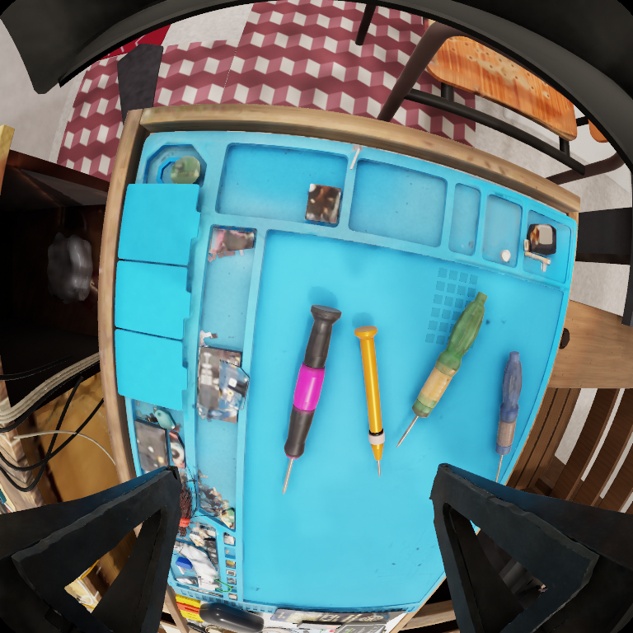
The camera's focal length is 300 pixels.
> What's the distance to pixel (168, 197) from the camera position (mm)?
150 millimetres
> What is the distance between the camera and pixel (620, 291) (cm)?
94.0 centimetres
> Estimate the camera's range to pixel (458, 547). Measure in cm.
6.2 centimetres
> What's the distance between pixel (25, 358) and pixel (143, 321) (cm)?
44.5 centimetres
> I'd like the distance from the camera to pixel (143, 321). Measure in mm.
163 millimetres
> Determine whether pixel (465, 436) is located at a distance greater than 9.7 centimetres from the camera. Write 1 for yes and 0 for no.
1
